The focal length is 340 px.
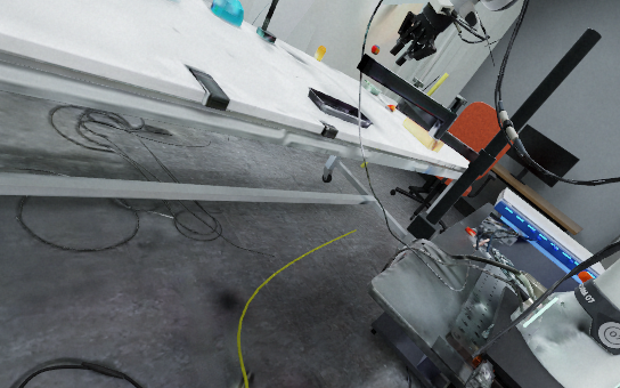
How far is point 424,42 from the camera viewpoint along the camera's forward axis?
83.5cm

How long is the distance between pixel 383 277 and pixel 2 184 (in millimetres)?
1060

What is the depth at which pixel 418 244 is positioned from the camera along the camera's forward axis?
2.556m

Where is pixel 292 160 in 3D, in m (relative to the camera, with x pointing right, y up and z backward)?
(-0.106, 0.249, -2.627)

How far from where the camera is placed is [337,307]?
5.093 feet

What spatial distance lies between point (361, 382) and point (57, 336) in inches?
38.53

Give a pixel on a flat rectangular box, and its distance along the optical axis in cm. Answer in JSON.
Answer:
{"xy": [520, 219], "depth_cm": 90.6}

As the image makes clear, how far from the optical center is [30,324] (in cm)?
97.0

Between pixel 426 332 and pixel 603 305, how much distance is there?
0.261 m

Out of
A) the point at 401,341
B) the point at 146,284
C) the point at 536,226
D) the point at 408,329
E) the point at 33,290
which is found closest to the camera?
the point at 408,329

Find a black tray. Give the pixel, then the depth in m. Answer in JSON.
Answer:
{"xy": [329, 108], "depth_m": 0.997}

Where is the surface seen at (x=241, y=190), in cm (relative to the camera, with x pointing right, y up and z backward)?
(-28.8, 1.3, -155.9)

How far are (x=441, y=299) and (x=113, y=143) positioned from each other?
1.669 metres

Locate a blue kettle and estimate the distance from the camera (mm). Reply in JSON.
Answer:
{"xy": [221, 3], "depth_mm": 1285}

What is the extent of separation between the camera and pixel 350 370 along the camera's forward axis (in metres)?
1.297

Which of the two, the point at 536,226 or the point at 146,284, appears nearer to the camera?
the point at 536,226

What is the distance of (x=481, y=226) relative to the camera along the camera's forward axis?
3.022ft

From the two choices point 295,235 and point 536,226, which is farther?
point 295,235

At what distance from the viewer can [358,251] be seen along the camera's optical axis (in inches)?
80.14

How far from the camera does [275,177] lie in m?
2.271
